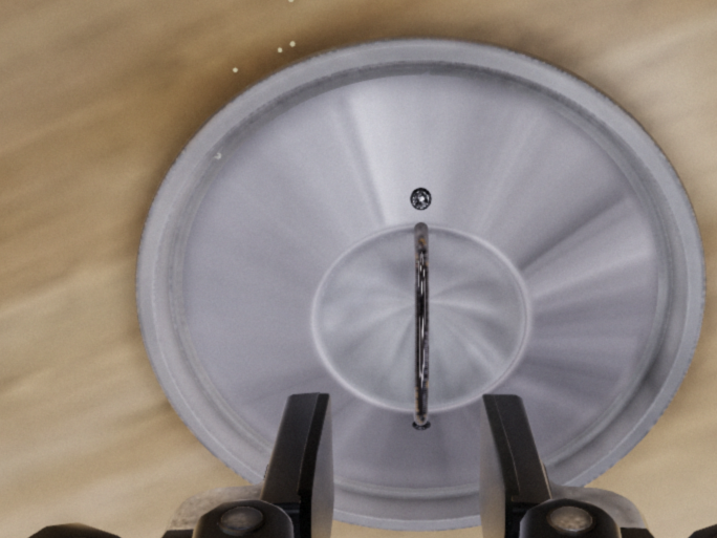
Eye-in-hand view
3D dist point <525, 364> to point <240, 378>: 64 mm
which nearer point <89, 381> or point <566, 48>: point <566, 48>
camera-to-point <525, 364> distance: 202 mm
lens-to-point <43, 50> distance: 183 mm
direct distance point <566, 48>–point <89, 381>: 130 mm
point <77, 104> distance from viewpoint: 188 mm
